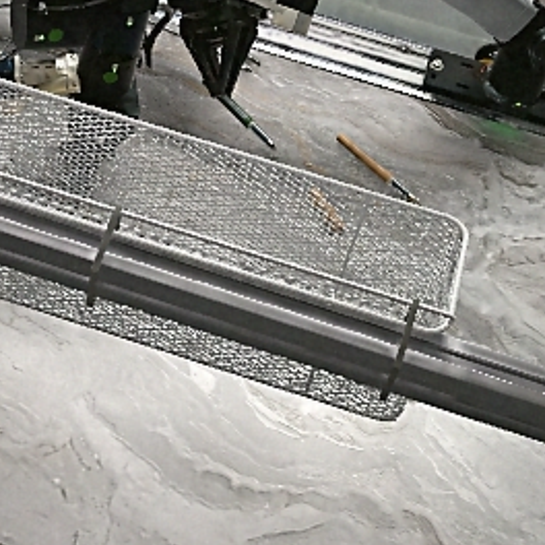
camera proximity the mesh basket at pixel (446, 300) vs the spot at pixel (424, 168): the mesh basket at pixel (446, 300)
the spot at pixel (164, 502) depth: 1130 mm
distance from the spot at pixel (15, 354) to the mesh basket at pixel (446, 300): 510 mm
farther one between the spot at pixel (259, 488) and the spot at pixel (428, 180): the spot at pixel (428, 180)
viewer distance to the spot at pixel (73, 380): 1191 mm
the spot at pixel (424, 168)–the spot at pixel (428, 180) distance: 19 mm
